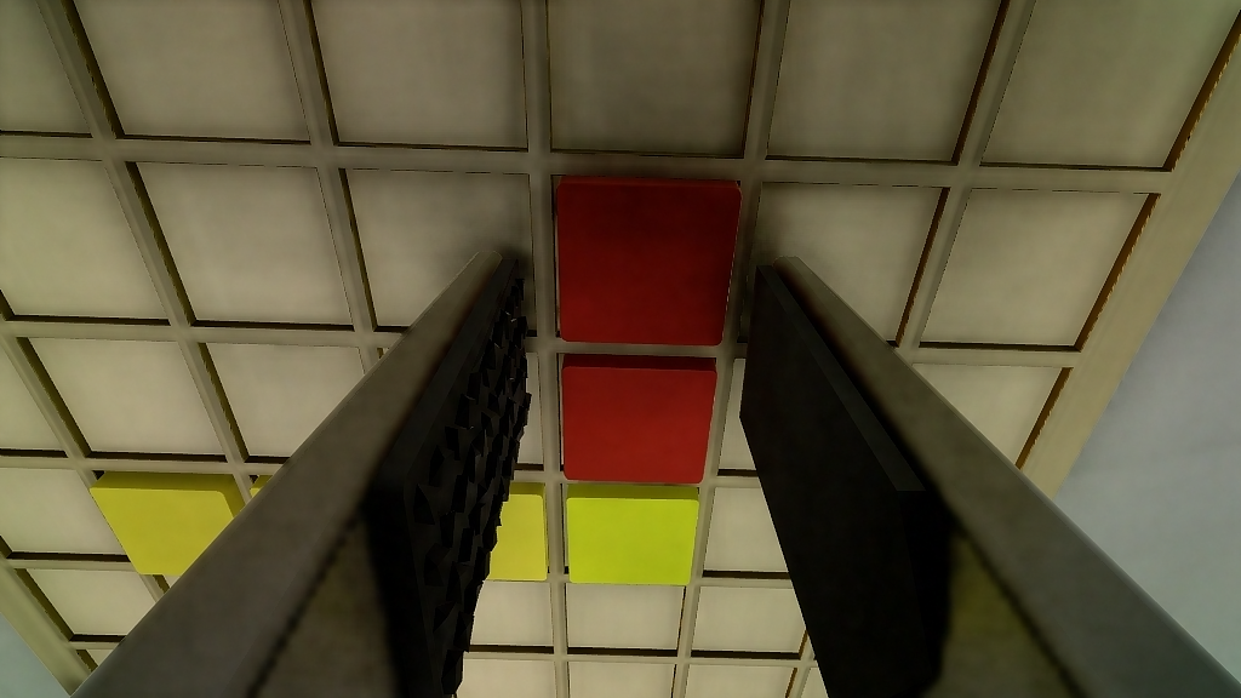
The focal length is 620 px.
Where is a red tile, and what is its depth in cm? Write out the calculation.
Position in the image: (644, 262)
Endpoints: (557, 258), (732, 263)
Size in the image = sqrt((732 - 557)**2 + (263 - 258)**2) = 175 px
Physical size ~ 2.5 cm
Depth = focal length * physical size / size in the image = 620 * 2.5 / 175 = 8.9 cm
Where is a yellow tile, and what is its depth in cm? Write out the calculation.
Position in the image: (621, 525)
Endpoints: (567, 533), (695, 536)
Size in the image = sqrt((695 - 567)**2 + (536 - 533)**2) = 128 px
Physical size ~ 2.5 cm
Depth = focal length * physical size / size in the image = 620 * 2.5 / 128 = 12.1 cm
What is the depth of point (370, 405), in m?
0.048
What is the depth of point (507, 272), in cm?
7.9
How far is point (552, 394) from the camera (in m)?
0.108
